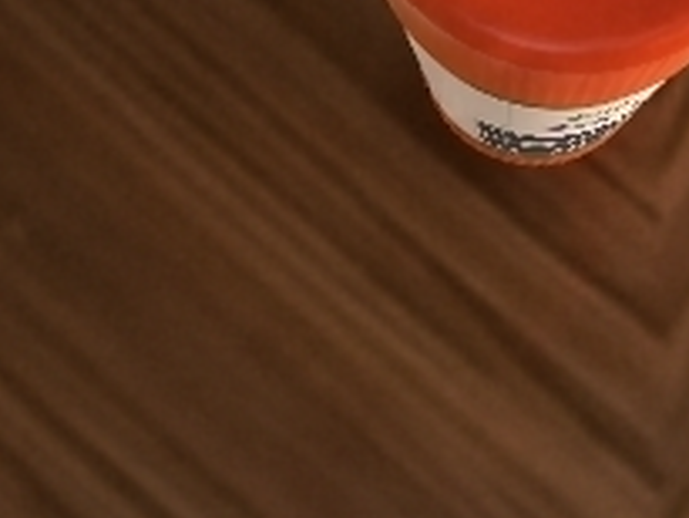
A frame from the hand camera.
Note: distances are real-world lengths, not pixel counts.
Going straight from the point at (643, 462) to the point at (361, 196) covers five centimetres.
The point at (478, 351) is at a depth of nineteen centimetres.
The point at (186, 274) appears at a camera distance of nineteen centimetres.
From the viewpoint of this photo, the point at (331, 85) is nineteen centimetres away.
The distance between the camera and the point at (478, 465) comes out to nineteen centimetres.
Measured in 3D, the distance from the point at (122, 452) to the point at (478, 351) is four centimetres.
